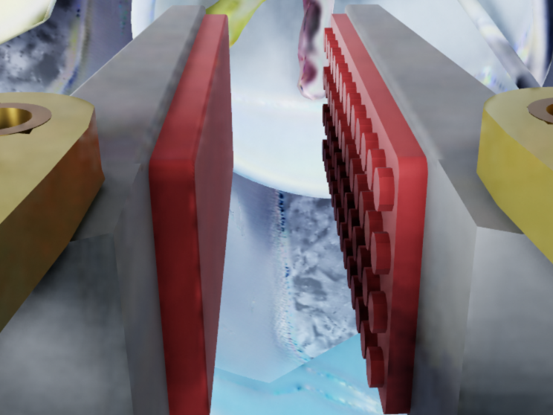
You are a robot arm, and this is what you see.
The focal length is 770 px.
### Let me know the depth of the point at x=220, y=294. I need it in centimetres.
7.5 cm

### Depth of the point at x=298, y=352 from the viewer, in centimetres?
37.4 cm

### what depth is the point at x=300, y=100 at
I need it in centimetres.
18.6 cm

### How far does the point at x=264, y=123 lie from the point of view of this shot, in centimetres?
17.6 cm

